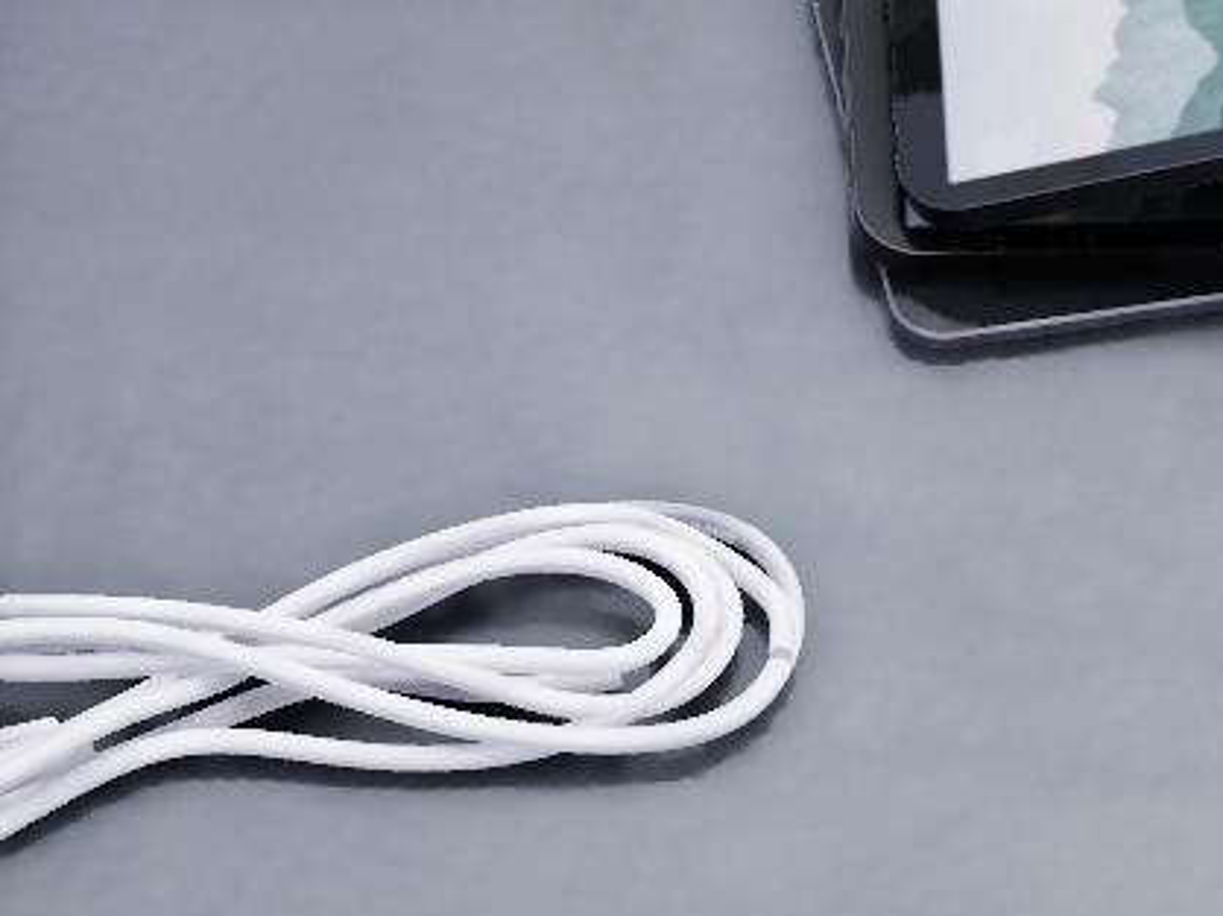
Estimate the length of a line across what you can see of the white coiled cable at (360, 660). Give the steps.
Real span ≈ 11.3 cm
Edge pixels: (120, 693), (801, 602)
Span in the image = sqrt((801 - 120)^2 + (693 - 602)^2) = 687 px
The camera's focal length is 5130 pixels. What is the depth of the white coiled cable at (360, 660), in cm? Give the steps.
Distance = focal length * real span / span in the image = 5130 * 11.3 / 687 = 84.4 cm
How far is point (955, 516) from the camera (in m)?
0.873
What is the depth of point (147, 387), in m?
0.881
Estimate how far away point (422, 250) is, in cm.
90.0
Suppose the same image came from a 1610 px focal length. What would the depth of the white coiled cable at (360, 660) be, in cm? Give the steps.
Distance = focal length * real span / span in the image = 1610 * 11.3 / 687 = 26.5 cm
